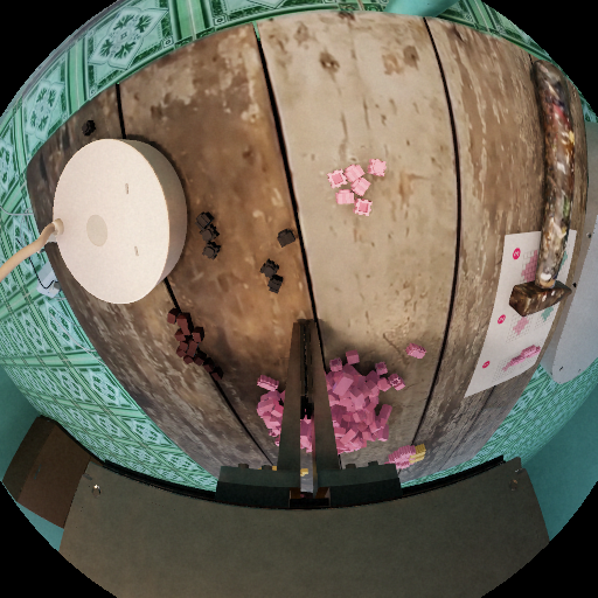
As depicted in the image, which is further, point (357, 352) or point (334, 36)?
point (357, 352)

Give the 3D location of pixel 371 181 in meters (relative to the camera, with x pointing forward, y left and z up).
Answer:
(0.110, -0.038, 0.061)

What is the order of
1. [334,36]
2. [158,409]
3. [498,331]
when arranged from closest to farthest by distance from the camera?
[334,36] → [498,331] → [158,409]

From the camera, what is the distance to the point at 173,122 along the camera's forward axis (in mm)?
91

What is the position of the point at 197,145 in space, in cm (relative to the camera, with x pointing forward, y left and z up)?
(9.9, 5.2, 7.9)

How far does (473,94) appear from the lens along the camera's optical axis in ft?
0.253

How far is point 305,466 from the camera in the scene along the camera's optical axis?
0.271m

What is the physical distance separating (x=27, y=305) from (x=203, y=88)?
42.06 inches

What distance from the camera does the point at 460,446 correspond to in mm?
283

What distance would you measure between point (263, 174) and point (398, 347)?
5.71 inches

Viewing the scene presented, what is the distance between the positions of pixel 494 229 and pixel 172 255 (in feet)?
0.649

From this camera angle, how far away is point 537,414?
93.7 centimetres

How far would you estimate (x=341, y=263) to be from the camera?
0.437ft

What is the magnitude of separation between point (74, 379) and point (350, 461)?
110.9 centimetres

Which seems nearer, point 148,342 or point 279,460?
point 279,460

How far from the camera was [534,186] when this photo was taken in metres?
0.100

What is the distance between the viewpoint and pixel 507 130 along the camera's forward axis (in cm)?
8.4
